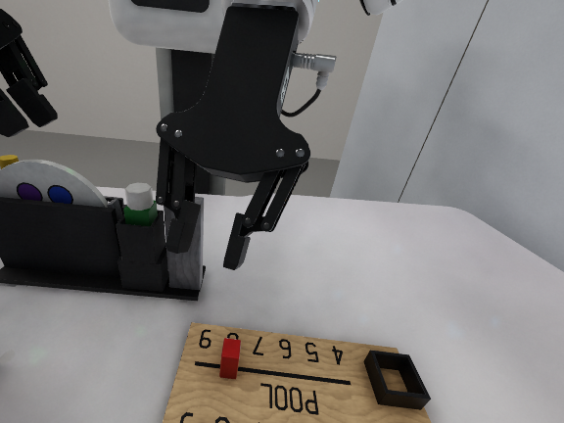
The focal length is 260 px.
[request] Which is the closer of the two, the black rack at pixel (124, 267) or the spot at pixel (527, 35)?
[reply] the black rack at pixel (124, 267)
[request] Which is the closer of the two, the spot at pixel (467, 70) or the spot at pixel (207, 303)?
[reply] the spot at pixel (207, 303)
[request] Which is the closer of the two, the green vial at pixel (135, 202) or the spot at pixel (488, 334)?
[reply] the green vial at pixel (135, 202)
